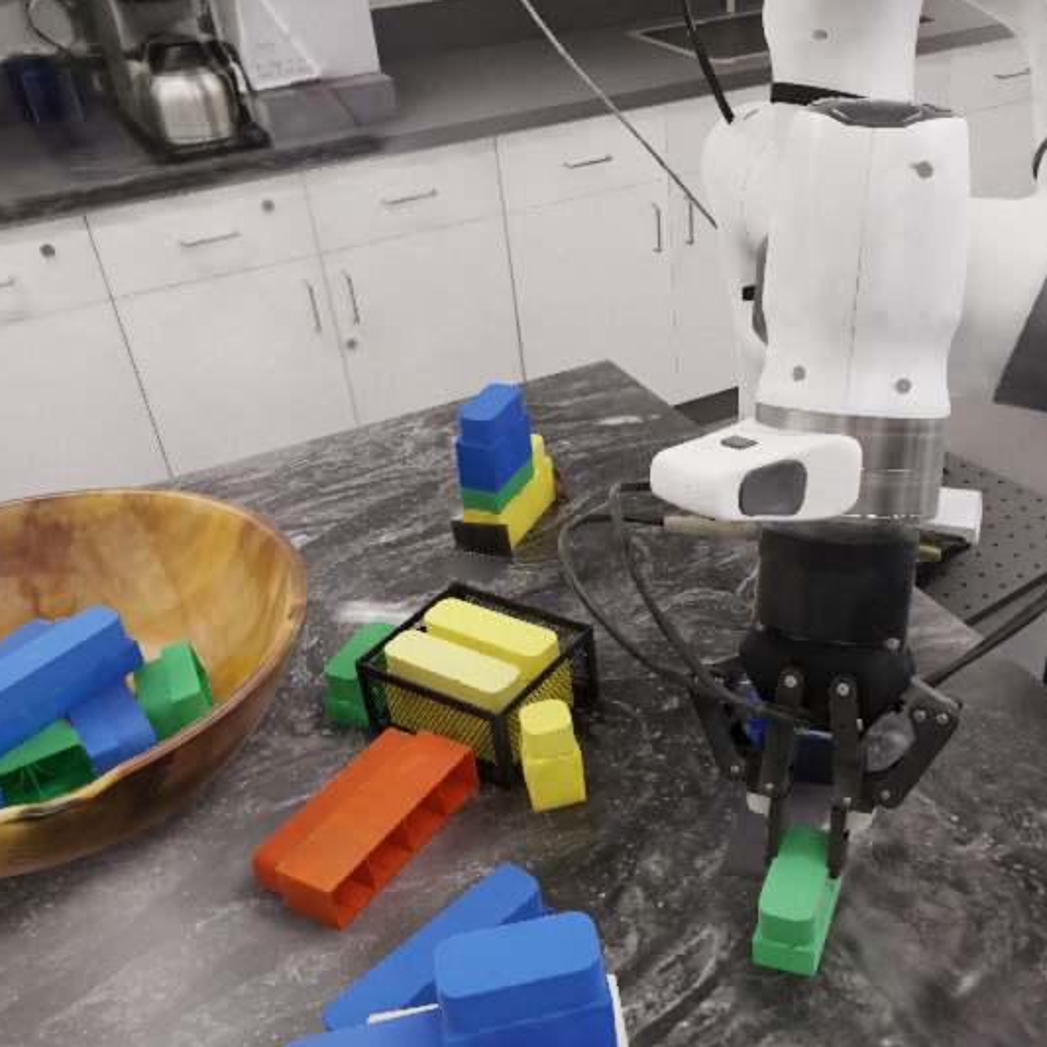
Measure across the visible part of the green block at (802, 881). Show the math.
Actual span ≈ 7.2 cm
Opposite edges: (777, 967), (818, 829)
Span in the image = √((818 - 777)² + (967 - 829)²) = 144 px
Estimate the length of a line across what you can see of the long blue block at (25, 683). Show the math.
Actual span ≈ 4.8 cm
Opposite edges: (7, 655), (52, 724)
Span in the image = √((52 - 7)² + (724 - 655)²) = 82 px
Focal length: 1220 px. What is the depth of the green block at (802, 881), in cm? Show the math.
Distance from the camera = focal length · actual span / span in the image = 1220 · 7.2 / 144 = 61.0 cm
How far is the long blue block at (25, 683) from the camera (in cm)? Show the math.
Distance from the camera = focal length · actual span / span in the image = 1220 · 4.8 / 82 = 71.4 cm
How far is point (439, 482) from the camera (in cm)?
104.4
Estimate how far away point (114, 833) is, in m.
0.67
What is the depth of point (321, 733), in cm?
78.8
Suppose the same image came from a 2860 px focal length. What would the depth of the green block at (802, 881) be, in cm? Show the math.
Distance from the camera = focal length · actual span / span in the image = 2860 · 7.2 / 144 = 143.0 cm
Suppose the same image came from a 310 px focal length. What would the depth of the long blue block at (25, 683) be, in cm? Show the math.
Distance from the camera = focal length · actual span / span in the image = 310 · 4.8 / 82 = 18.1 cm
